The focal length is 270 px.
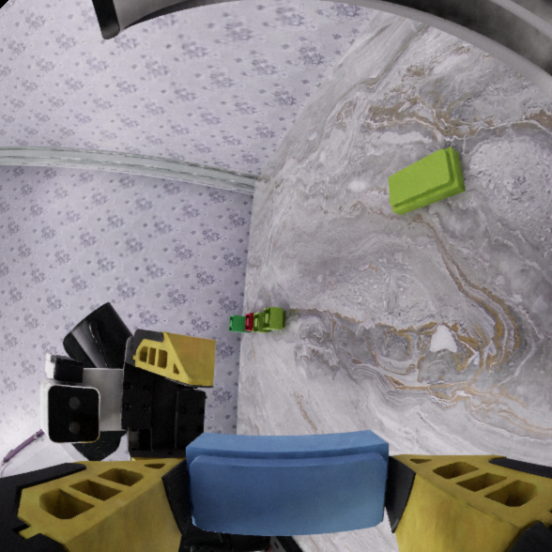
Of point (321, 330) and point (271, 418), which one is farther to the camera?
point (271, 418)

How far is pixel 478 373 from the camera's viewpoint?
117mm

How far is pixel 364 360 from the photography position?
0.712 ft

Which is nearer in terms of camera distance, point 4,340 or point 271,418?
point 271,418

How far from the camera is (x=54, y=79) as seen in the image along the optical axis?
325 mm

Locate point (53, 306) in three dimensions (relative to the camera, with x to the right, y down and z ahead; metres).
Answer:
(-0.549, 0.071, 0.506)

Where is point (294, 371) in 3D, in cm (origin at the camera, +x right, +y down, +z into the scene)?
(2.4, 12.5, 34.0)

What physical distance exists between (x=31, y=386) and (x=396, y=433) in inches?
30.22

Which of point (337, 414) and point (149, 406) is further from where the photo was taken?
point (337, 414)

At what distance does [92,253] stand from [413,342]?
69.3 centimetres

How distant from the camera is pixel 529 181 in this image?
96 mm

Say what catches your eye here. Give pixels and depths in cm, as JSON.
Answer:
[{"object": "long lime green toy brick", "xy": [428, 177], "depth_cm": 15.5}]

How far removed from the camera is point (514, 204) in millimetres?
106

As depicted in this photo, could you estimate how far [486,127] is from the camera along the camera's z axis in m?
0.120

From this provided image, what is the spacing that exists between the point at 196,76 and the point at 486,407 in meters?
0.603

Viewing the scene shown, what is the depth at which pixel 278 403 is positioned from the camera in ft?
1.220

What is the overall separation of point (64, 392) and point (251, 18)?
0.509m

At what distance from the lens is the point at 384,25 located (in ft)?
0.713
